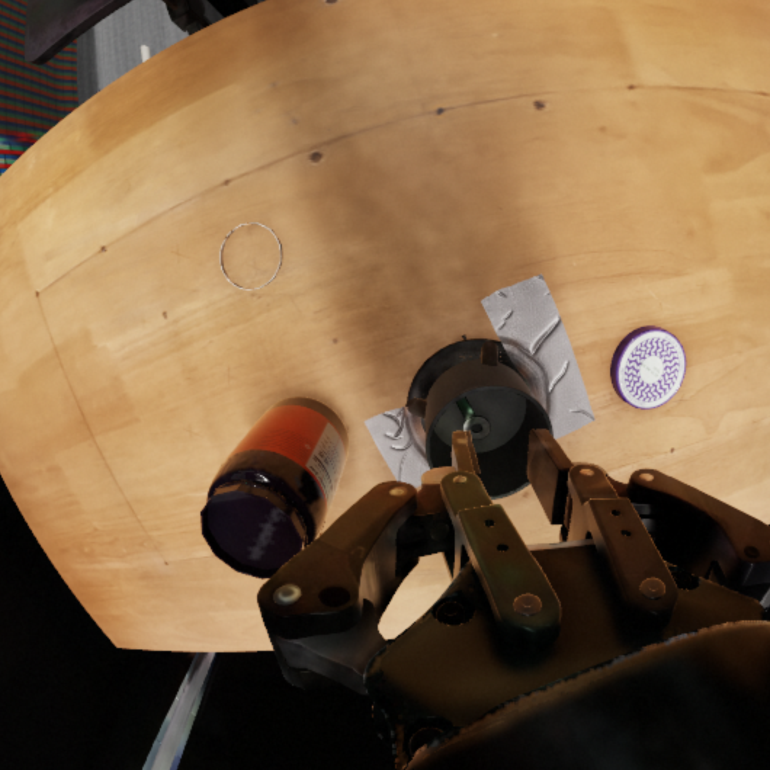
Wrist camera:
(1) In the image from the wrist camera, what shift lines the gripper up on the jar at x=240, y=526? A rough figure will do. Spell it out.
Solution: thirteen centimetres left, six centimetres down
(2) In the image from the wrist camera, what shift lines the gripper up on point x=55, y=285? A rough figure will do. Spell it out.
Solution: thirty-six centimetres left, nine centimetres up
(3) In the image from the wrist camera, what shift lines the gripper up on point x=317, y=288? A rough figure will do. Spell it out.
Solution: ten centimetres left, six centimetres up
